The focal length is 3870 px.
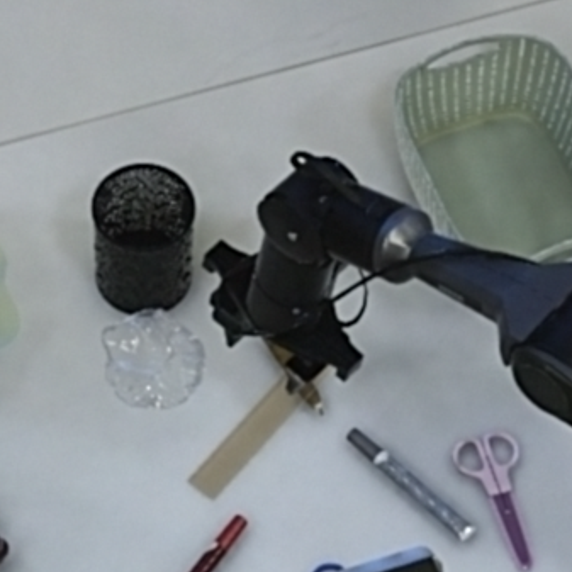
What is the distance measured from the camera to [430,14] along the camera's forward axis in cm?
329.8

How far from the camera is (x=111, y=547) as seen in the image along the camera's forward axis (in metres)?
3.02

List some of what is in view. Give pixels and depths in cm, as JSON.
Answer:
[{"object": "brown ruler", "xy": [219, 460], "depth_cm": 306.0}, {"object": "green basket", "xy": [515, 163], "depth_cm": 321.7}, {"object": "black mesh pen holder", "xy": [140, 282], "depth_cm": 308.7}, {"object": "clear plastic sheet", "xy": [148, 353], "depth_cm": 309.4}]

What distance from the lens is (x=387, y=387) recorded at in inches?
122.29

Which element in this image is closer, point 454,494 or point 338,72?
point 454,494

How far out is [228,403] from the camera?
10.153 feet

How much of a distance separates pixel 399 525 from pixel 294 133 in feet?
1.24

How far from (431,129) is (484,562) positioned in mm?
401

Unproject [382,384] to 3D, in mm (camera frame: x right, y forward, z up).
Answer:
(78, 3108, -79)

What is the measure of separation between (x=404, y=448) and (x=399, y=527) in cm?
7.0

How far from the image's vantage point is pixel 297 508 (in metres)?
3.05

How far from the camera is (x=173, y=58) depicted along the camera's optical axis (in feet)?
10.71

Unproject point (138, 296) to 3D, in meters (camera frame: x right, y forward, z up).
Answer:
(-0.119, 3.105, -0.008)

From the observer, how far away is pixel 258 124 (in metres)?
3.23

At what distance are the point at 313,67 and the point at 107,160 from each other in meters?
0.20

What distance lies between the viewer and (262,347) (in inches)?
122.93
